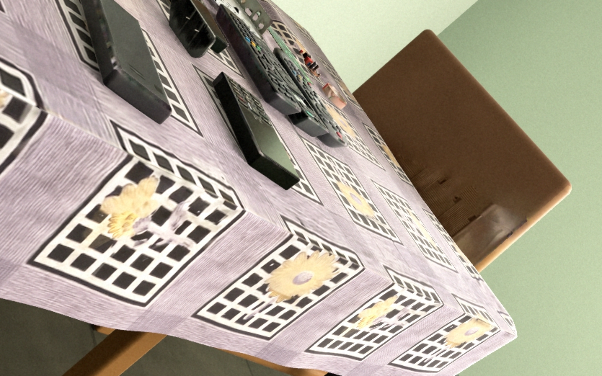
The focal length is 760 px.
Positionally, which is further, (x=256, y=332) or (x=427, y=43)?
(x=427, y=43)

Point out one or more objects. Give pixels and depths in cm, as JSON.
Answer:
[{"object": "black slim phone", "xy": [108, 29], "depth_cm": 53.9}, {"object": "black remote", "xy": [273, 91], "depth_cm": 83.7}, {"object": "black feature phone", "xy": [257, 137], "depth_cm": 65.7}]

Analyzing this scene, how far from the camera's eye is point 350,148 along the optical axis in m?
1.053

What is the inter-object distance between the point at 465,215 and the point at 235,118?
63.4 cm

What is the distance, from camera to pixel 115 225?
509 millimetres

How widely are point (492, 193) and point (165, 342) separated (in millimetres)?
915

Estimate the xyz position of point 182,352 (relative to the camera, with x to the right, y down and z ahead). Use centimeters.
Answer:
(-28.2, 39.1, 181.6)

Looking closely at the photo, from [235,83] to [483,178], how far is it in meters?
0.627

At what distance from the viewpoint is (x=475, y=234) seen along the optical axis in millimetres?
1190

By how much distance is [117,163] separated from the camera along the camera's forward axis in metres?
0.459

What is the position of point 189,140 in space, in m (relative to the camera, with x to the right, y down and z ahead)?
(-0.082, -0.035, 0.563)

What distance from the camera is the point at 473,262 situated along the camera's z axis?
1.168 m

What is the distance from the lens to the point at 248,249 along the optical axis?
595 millimetres

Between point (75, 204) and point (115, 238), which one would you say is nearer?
point (75, 204)

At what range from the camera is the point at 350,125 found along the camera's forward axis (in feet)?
3.924

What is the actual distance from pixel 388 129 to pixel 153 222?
90.1 centimetres

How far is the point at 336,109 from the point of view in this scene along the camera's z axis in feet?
3.913

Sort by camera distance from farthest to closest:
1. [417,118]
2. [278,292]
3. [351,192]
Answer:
[417,118] > [351,192] > [278,292]
